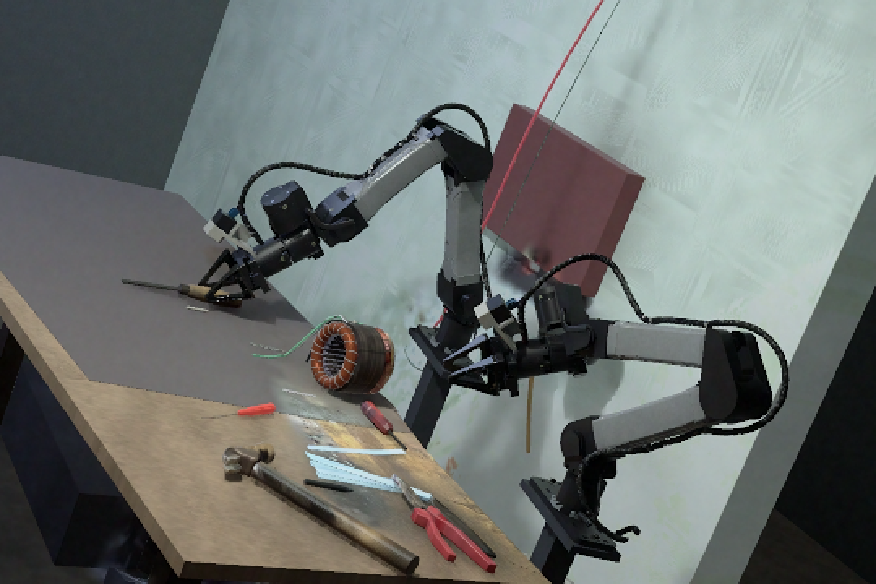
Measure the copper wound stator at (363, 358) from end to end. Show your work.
Actual size ≈ 13.1 cm
Edge pixels: (311, 351), (394, 363)
Apparent size = √((394 − 311)² + (363 − 351)²) = 84 px
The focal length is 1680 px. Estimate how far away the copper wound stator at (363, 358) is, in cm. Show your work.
Distance = focal length × actual size / apparent size = 1680 × 13.1 / 84 = 262.0 cm
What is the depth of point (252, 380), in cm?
253.2
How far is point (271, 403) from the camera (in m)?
2.473
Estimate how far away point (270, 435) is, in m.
2.353
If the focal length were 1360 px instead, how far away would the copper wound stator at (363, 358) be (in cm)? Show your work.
Distance = focal length × actual size / apparent size = 1360 × 13.1 / 84 = 212.1 cm
